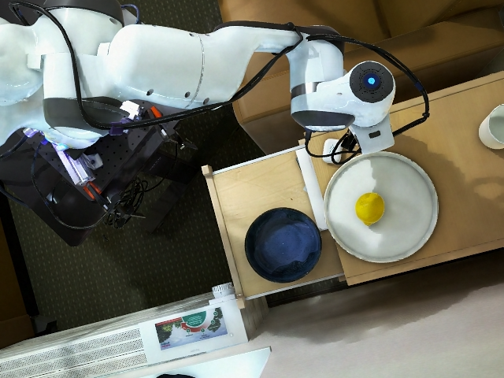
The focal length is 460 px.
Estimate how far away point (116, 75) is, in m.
0.61
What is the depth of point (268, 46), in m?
0.76
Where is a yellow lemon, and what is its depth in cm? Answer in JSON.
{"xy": [365, 205], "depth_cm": 105.3}
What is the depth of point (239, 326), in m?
1.28
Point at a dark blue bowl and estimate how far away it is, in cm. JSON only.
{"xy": [273, 256], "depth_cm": 117.3}
